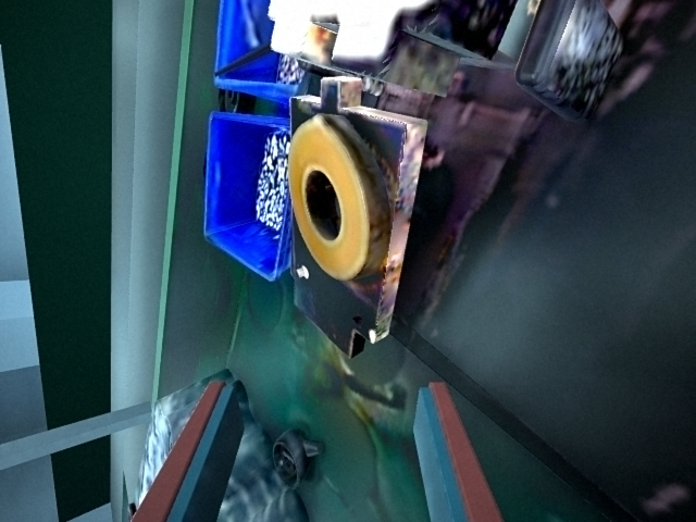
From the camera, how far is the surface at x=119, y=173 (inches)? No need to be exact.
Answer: 49 inches
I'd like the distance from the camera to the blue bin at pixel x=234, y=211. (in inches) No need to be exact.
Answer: 13 inches
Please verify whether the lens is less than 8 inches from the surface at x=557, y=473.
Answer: yep
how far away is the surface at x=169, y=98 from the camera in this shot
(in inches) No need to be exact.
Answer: 25 inches
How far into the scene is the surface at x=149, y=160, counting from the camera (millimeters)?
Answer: 801 millimeters
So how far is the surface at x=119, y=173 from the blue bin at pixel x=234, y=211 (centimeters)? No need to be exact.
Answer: 123 centimeters
